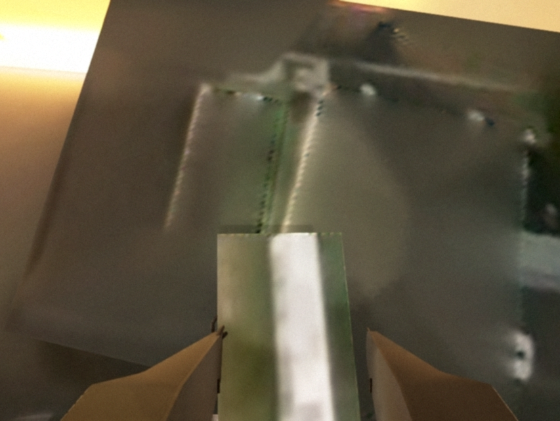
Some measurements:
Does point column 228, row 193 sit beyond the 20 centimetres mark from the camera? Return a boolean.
false
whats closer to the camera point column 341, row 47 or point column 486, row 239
Should be point column 486, row 239.
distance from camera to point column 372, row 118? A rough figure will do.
It's 14 centimetres away.
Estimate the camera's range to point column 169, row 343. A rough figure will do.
Estimated at 13 centimetres.
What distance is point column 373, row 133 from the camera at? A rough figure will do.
14 centimetres.
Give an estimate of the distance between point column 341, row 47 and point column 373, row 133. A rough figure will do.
Best guess: 3 centimetres.
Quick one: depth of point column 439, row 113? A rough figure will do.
Around 14 centimetres.
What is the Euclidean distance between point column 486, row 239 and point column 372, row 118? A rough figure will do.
Roughly 5 centimetres.
